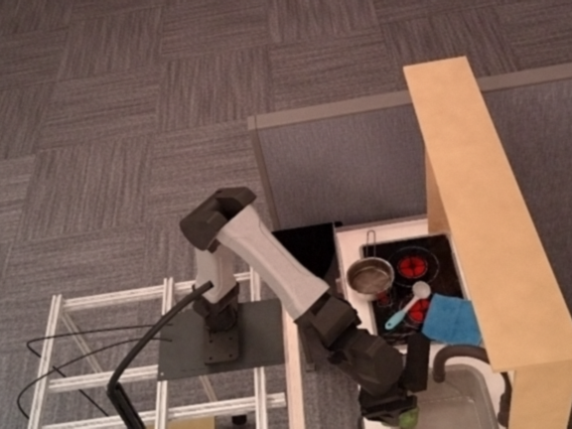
Operator: Is the spot at (431, 397) in front of the spot at (499, 274), as seen from the camera?
1. Yes 2. No
Robot: 2
Operator: Camera-to-silver pot at (378, 272) range?
1. 11.54 m 2. 3.10 m 3. 5.98 m 4. 1.61 m
Robot: 4
Operator: Would the spot at (474, 422) be more than 0.9 m from the camera in this shot?
1. No 2. Yes
Robot: 2
Operator: Distance between the spot at (431, 397) and the silver pot at (378, 272) please
1. 0.62 m 2. 0.13 m 3. 0.29 m
Robot: 3
Operator: Camera distance of the spot at (214, 153)?
1. 9.77 m 2. 5.38 m 3. 2.97 m
Robot: 3
Operator: The spot at (237, 285) or the spot at (569, 177), farther from camera?
1. the spot at (569, 177) 2. the spot at (237, 285)
Robot: 1
Operator: So how far away from us is the spot at (239, 401) in this picture?
1. 2.96 m 2. 1.47 m 3. 0.36 m 4. 0.73 m
Robot: 2
